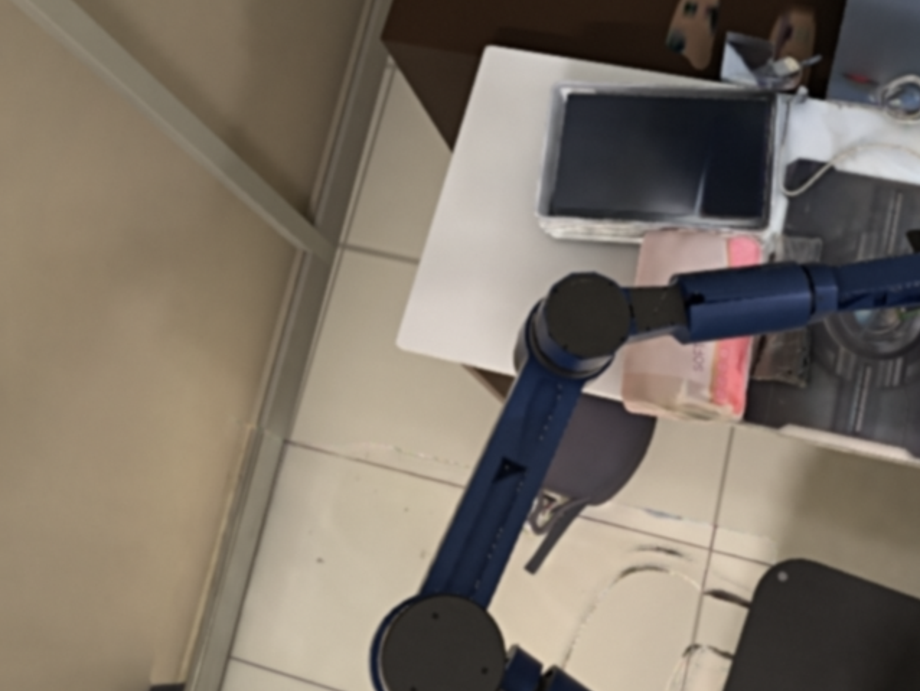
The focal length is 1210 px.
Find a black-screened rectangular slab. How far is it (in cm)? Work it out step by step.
Position in the image: (655, 156)
Edge pixels: (559, 152), (768, 163)
Span in the image = sqrt((768 - 559)**2 + (163 - 152)**2) = 209 px
Actual span ~ 24.2 cm
Distance = focal length * actual span / span in the image = 1210 * 24.2 / 209 = 140.1 cm
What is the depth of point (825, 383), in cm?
136.5
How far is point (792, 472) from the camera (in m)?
2.14
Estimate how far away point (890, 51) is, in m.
1.48
